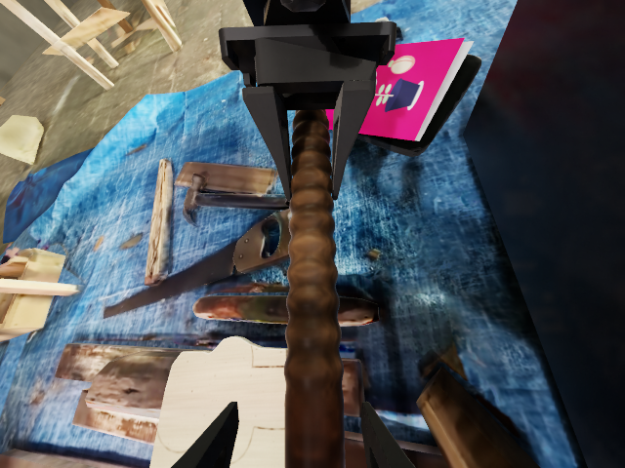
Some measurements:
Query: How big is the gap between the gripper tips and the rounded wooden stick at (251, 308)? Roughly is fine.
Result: approx 0.25 meters
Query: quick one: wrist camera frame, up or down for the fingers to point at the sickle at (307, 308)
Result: Go up.
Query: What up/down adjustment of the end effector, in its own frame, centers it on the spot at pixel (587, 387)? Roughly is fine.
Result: The gripper should go 0.06 meters down.
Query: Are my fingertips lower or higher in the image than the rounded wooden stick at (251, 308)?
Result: In the image, the fingertips appear lower than the rounded wooden stick at (251, 308).
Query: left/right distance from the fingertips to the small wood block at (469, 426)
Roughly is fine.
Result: Best guess: 0.16 meters right.
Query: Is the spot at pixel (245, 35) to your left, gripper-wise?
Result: Yes.
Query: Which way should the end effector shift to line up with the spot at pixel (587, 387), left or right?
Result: Going by the photo, right.
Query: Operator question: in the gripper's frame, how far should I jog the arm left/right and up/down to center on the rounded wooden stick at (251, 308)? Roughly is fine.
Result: It's 0.09 meters left and 0.08 meters down.
